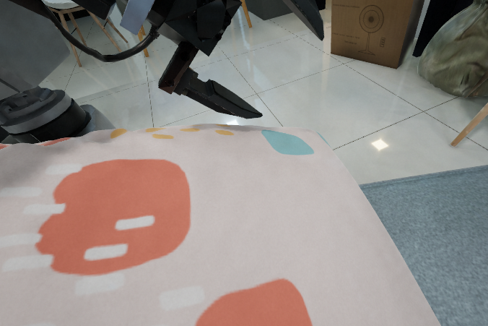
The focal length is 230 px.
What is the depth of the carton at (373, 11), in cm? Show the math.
Real size ≈ 49.0 cm
Edge pixels: (331, 2), (418, 22)
Size in pixels = √((418 - 331)² + (22 - 2)²) = 89 px
Distance from the camera = focal length × real size / size in pixels = 230 × 49.0 / 89 = 126.6 cm
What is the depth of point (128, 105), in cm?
146.1
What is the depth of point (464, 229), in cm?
32.2
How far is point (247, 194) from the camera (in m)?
0.15
